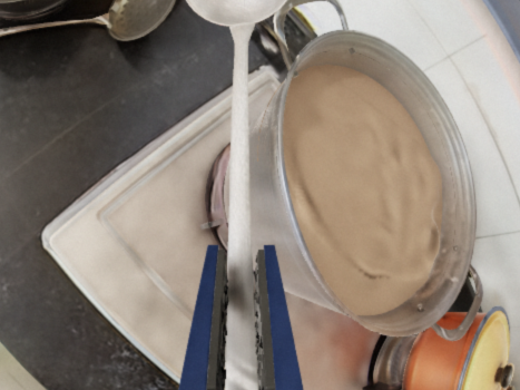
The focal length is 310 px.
The fingertips lie closer to one of the orange enamel pot at pixel (435, 377) and the steel stockpot at pixel (353, 235): the steel stockpot.
